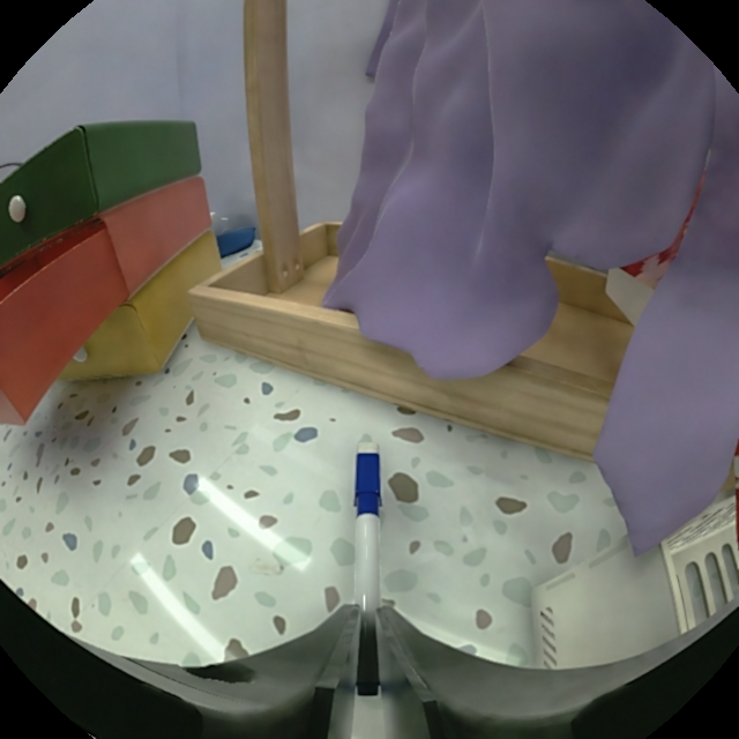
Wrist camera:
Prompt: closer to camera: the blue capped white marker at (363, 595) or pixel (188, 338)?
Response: blue capped white marker at (363, 595)

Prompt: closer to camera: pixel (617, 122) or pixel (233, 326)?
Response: pixel (617, 122)

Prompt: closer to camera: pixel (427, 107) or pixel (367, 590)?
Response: pixel (367, 590)

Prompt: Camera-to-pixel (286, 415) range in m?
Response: 0.211

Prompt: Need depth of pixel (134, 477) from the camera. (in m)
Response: 0.165

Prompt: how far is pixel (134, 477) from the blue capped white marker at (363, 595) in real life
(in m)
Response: 0.175

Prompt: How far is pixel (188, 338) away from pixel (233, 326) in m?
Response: 0.086

